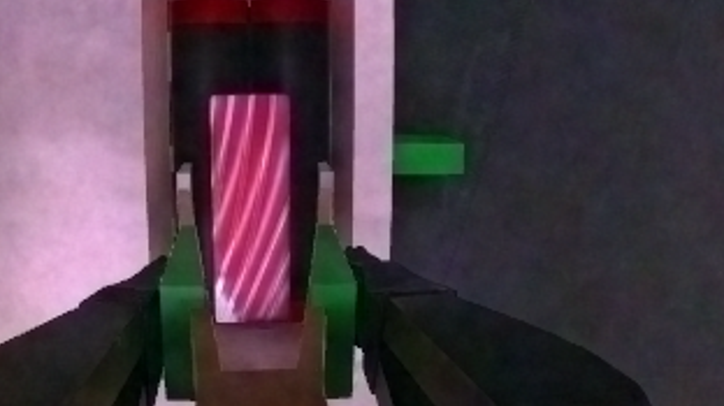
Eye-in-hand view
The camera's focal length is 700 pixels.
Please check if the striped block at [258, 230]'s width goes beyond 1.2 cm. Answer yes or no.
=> yes
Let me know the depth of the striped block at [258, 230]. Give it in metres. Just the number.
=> 0.233
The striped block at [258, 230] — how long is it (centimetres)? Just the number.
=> 7.8
